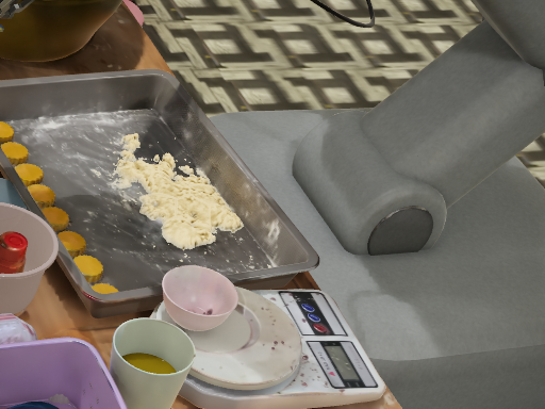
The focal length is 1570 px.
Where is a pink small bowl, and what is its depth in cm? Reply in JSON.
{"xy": [196, 298], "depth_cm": 173.5}
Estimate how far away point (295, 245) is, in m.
1.87
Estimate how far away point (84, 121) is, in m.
2.04
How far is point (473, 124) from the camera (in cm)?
208.7
